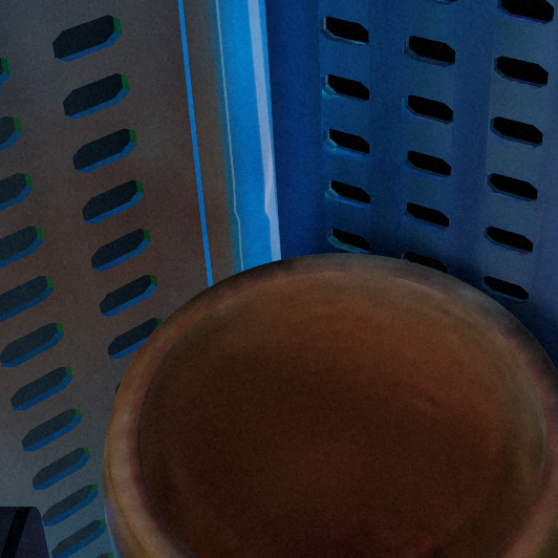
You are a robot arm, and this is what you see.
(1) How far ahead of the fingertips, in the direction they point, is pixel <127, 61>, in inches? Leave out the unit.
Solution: 1.4
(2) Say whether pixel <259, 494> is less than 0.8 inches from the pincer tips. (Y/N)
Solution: N
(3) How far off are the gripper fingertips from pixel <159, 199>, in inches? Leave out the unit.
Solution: 2.1
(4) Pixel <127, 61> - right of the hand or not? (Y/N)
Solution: N
